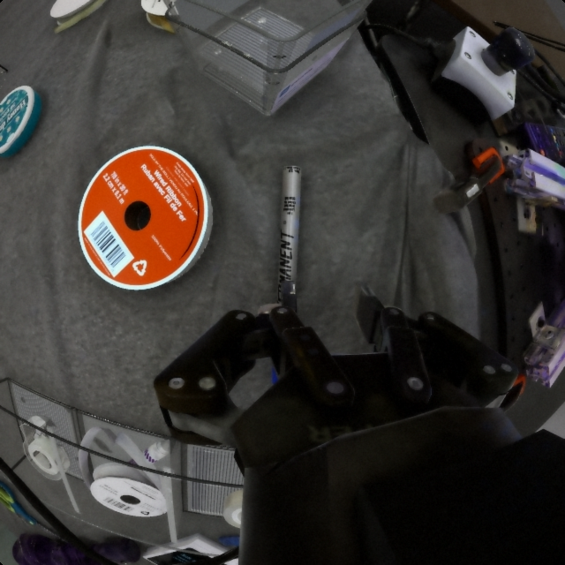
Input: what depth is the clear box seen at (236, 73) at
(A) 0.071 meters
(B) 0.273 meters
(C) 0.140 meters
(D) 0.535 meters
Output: (C) 0.140 meters
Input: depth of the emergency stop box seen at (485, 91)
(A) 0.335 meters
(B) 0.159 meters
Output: (B) 0.159 meters
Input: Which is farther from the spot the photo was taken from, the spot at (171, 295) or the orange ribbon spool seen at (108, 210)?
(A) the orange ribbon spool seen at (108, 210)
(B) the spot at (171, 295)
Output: (B) the spot at (171, 295)
